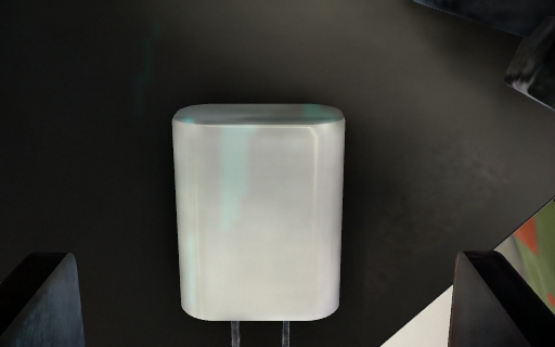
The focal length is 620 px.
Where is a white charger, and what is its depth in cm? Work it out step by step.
Location: (261, 206)
Edges: (258, 104), (258, 320)
Span in the image = 320 - 104 = 216 px
Real span: about 5.0 cm
Distance from the camera = focal length * real span / span in the image = 620 * 5.0 / 216 = 14.4 cm
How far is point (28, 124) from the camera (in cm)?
15.6
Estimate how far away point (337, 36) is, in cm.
15.0
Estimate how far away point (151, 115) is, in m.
0.155
